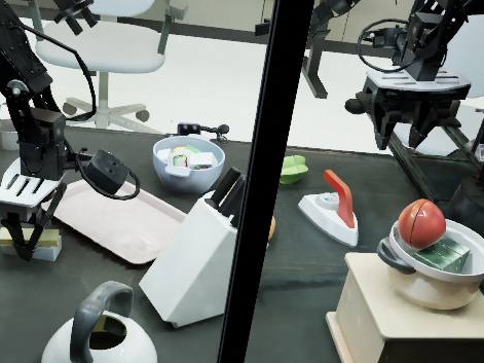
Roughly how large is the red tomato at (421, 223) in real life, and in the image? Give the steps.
Real size ≈ 5.3 cm
Endpoints: (400, 238), (440, 211)
Apparent size = sqrt((440 - 400)^2 + (238 - 211)^2) = 48 px
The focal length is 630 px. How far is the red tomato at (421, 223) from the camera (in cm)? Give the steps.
Depth = focal length * real size / apparent size = 630 * 5.3 / 48 = 69.6 cm
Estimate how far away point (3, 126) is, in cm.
109.9
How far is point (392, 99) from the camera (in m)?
0.832
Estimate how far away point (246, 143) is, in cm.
122.6
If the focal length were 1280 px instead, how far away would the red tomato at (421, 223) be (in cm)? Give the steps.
Depth = focal length * real size / apparent size = 1280 * 5.3 / 48 = 141.3 cm
